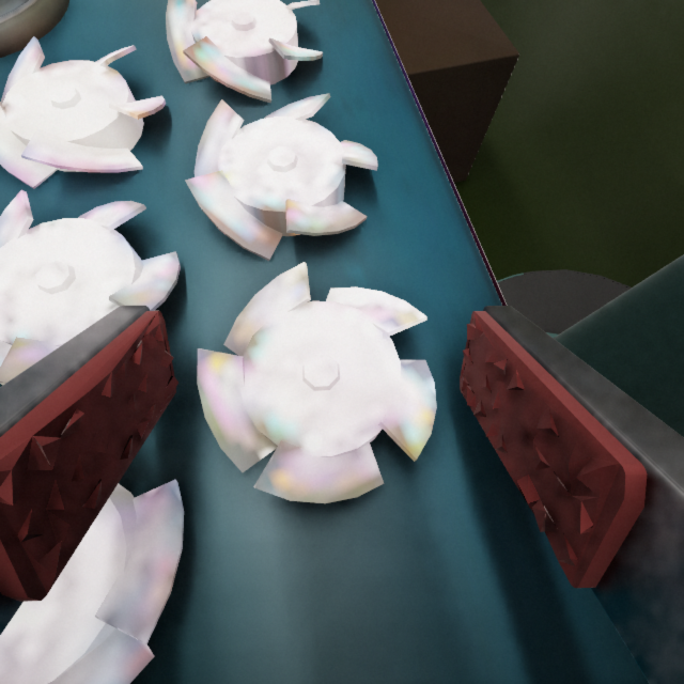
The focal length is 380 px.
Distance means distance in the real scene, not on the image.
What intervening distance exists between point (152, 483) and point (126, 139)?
92 millimetres

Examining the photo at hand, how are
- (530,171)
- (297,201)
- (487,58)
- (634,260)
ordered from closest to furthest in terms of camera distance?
(297,201) < (487,58) < (634,260) < (530,171)

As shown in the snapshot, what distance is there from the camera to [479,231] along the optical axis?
3.394ft

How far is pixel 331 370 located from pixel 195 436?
1.27 inches

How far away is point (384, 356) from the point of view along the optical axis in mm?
78

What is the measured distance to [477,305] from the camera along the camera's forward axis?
9.4 centimetres

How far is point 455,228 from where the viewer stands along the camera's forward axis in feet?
0.34

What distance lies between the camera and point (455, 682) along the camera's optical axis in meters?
0.07

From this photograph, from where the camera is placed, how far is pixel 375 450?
8.0cm

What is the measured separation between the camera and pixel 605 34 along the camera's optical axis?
1.39m

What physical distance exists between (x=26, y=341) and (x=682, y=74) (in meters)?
1.97

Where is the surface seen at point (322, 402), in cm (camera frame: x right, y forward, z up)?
(-0.4, 7.4, -1.2)

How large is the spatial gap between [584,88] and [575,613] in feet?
5.50

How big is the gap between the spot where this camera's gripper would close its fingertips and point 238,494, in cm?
3.3

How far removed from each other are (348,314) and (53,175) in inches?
3.64

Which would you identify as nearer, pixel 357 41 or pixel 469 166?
pixel 357 41

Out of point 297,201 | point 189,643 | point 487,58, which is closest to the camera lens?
point 189,643

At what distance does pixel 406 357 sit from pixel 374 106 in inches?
3.27

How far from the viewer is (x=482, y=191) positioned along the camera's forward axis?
1.09m

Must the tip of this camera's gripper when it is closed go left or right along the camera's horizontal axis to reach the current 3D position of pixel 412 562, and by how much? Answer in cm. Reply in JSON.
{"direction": "right", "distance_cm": 1.7}

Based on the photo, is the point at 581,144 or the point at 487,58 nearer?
the point at 487,58

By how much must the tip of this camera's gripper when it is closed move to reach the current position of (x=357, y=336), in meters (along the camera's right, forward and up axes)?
(0.007, 0.008, 0.003)

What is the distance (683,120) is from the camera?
122.7 cm

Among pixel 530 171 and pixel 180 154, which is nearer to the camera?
pixel 180 154

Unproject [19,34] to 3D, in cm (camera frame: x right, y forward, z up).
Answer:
(-10.2, 12.2, 9.7)

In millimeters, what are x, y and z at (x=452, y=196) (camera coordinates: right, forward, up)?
(31, 107, 41)

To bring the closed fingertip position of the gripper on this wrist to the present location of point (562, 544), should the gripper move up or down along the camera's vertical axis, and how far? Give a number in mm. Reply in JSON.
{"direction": "down", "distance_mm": 20}
